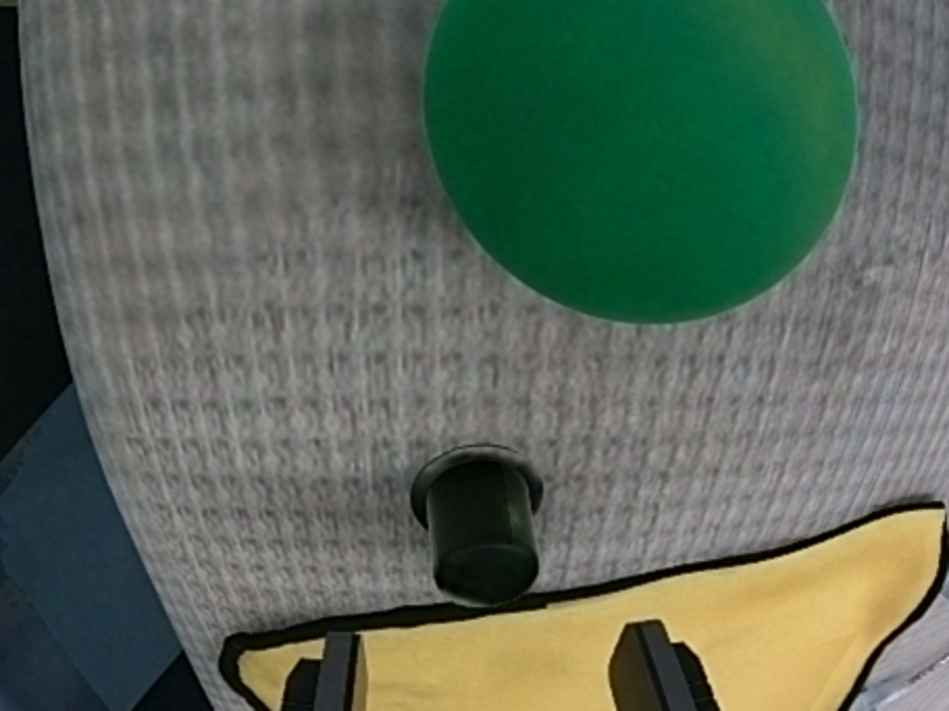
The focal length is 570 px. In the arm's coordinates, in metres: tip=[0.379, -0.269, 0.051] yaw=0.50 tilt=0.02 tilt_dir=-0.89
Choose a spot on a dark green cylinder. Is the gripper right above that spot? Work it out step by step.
Dark green cylinder: at (475, 522)
Going straight down, the gripper lands at: (487, 596)
Error right in the picture ~ -0.004 m
Error up in the picture ~ 0.018 m
Picture right, in the arm's axes = (cos(yaw), sin(yaw)) = (cos(0.50), sin(0.50)) = (0.878, 0.479)
Picture up, in the arm's axes = (-sin(yaw), cos(yaw)) = (-0.479, 0.878)
Move = error right * picture right + error up * picture up = -0.004 * (0.878, 0.479) + 0.018 * (-0.479, 0.878) = (-0.012, 0.014) m
New position = tip + move = (0.379, -0.269) + (-0.012, 0.014) = (0.367, -0.255) m
Length of the move = sqrt((-0.012)**2 + 0.014**2) = 0.018 m
Lined up (within 0.02 m)? 0.018 < 0.02, so yes
